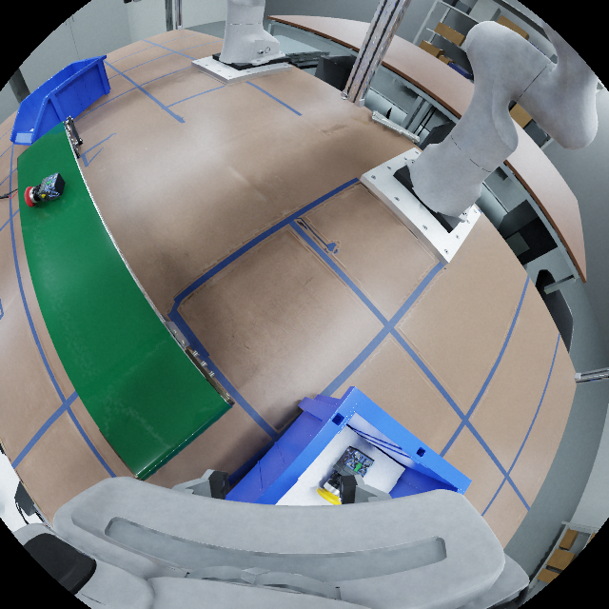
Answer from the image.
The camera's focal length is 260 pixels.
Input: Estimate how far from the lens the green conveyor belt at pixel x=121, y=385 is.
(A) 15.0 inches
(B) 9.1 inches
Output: B
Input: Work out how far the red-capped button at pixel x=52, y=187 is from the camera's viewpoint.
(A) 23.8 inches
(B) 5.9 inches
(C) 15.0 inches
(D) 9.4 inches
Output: D
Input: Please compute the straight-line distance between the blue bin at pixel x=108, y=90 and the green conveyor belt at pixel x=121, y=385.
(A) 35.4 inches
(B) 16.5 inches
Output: A
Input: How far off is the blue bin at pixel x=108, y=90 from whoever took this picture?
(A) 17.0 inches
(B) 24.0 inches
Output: A
